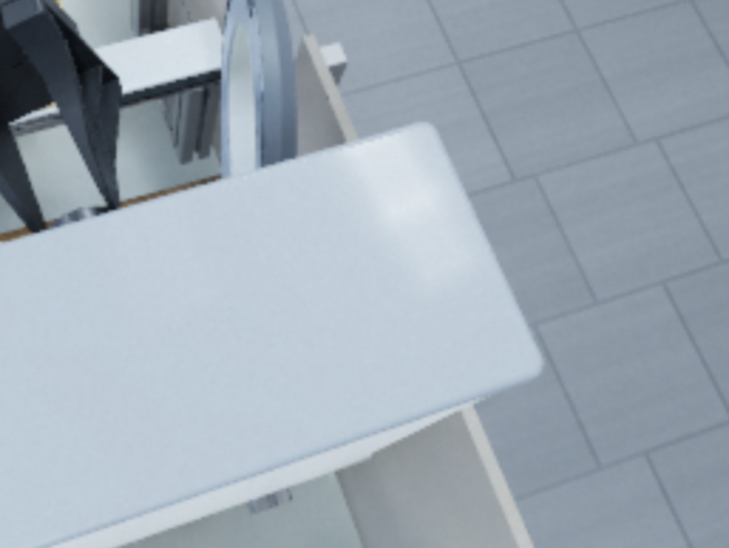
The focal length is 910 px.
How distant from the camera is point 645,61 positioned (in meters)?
2.25

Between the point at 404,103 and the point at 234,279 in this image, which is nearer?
the point at 234,279

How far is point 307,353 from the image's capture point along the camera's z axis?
433mm

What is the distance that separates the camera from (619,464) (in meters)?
1.92

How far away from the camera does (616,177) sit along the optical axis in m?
2.13

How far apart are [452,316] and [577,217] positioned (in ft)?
5.48

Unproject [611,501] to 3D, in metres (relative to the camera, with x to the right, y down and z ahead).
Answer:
(0.459, 0.438, 1.891)

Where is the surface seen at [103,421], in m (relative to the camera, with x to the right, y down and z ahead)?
(-0.119, 0.067, 0.400)

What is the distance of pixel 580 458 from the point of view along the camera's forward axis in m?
1.90

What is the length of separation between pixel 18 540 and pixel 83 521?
2.9cm

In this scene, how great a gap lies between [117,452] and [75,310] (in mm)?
70

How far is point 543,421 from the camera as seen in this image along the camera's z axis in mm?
1908

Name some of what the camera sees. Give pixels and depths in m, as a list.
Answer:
- washing machine door [251, 18]: 0.670 m

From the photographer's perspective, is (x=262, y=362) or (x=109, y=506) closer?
(x=109, y=506)

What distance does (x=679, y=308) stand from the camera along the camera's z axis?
2061mm

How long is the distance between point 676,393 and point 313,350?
169.9 centimetres

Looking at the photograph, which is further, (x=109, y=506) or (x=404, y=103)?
(x=404, y=103)

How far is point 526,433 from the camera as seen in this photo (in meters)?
1.89
